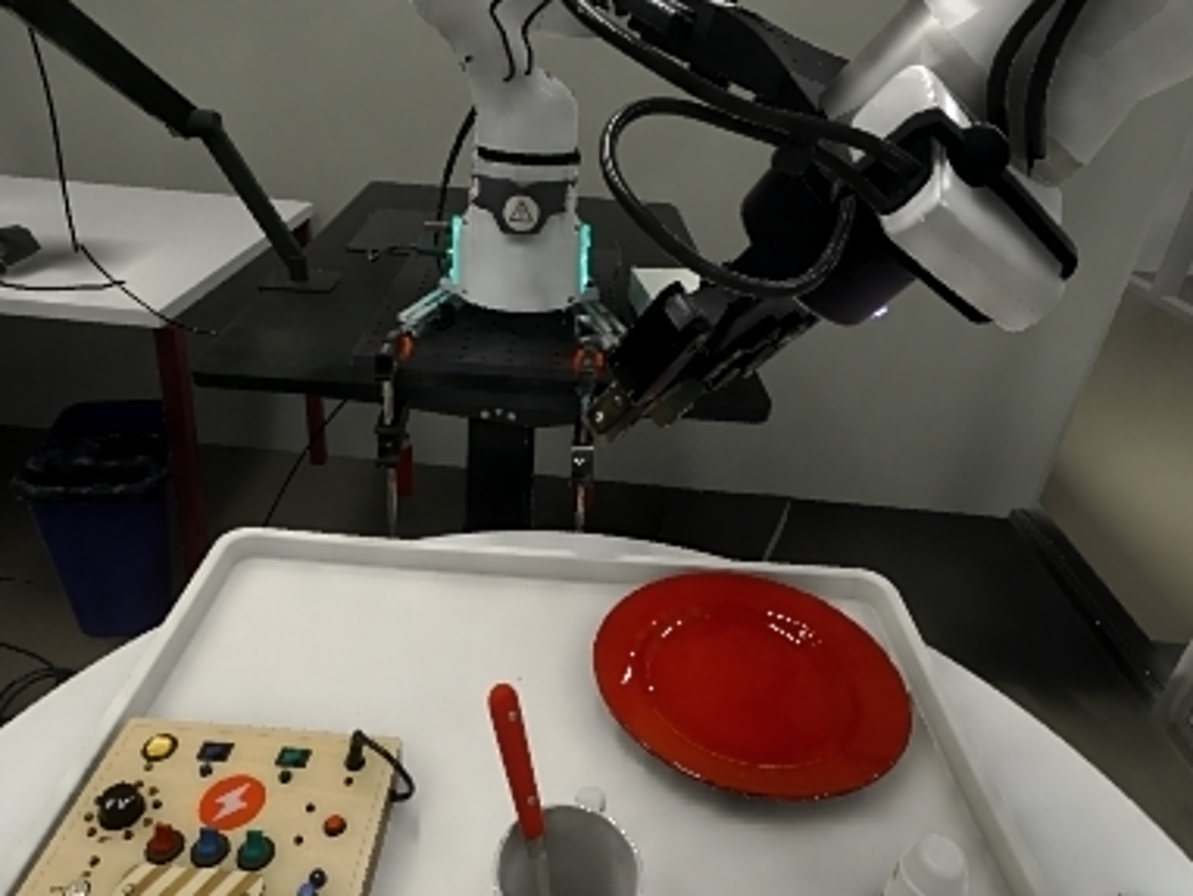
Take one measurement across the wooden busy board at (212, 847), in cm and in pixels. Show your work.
Actual size ≈ 19.6 cm
Edge pixels: (56, 836), (377, 860)
Size in pixels = √((377 − 56)² + (860 − 836)²) = 322 px
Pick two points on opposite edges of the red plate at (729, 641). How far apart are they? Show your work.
Actual size ≈ 25.5 cm
Edge pixels: (597, 635), (908, 738)
Size in pixels = √((908 − 597)² + (738 − 635)²) = 328 px
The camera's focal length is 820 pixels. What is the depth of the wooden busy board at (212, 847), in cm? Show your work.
Depth = focal length × actual size / size in pixels = 820 × 19.6 / 322 = 49.9 cm
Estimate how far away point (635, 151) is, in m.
1.941
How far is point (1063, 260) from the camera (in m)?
0.266
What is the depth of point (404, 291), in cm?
103.1
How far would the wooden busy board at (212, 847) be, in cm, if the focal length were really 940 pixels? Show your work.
Depth = focal length × actual size / size in pixels = 940 × 19.6 / 322 = 57.2 cm
